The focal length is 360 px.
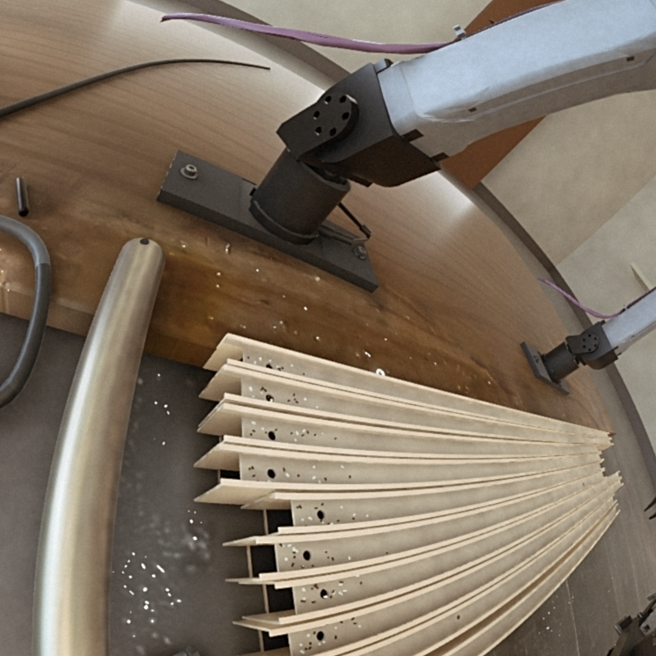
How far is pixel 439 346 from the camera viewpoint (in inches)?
14.63

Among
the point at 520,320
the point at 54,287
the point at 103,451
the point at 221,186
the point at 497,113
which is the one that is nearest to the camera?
the point at 103,451

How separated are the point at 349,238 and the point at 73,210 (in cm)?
22.6

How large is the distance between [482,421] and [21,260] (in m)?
0.368

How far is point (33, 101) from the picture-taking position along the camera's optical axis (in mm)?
194

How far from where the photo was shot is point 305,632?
0.385ft

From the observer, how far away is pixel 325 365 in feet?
0.732

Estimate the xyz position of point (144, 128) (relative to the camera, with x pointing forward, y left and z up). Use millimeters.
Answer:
(279, 171, 194)

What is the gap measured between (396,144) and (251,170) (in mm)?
201

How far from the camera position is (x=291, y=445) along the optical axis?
0.166 meters

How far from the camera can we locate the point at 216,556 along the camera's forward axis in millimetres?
143

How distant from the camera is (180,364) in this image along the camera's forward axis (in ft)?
0.642

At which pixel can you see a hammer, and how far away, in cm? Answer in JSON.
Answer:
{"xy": [81, 518], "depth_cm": 8.2}

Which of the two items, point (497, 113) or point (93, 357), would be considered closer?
point (93, 357)

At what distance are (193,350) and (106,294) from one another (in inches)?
2.40

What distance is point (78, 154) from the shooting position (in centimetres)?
20.6

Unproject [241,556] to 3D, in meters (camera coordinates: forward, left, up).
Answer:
(0.150, 0.041, -0.113)

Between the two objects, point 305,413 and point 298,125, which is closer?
point 305,413
